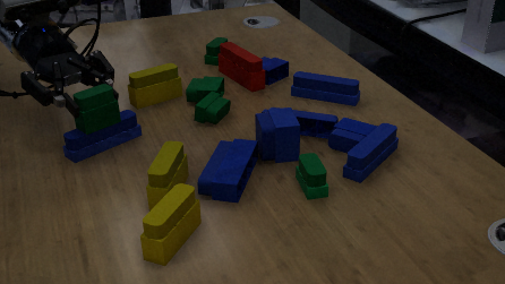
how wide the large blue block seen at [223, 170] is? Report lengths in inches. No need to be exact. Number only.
3
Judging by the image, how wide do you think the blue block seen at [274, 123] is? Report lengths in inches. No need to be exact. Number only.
3
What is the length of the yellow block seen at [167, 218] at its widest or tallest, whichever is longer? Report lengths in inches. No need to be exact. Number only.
4
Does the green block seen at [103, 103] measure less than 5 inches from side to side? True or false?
True
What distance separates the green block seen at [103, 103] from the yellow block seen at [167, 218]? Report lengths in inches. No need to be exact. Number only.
12
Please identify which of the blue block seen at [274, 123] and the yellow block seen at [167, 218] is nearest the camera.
yellow block
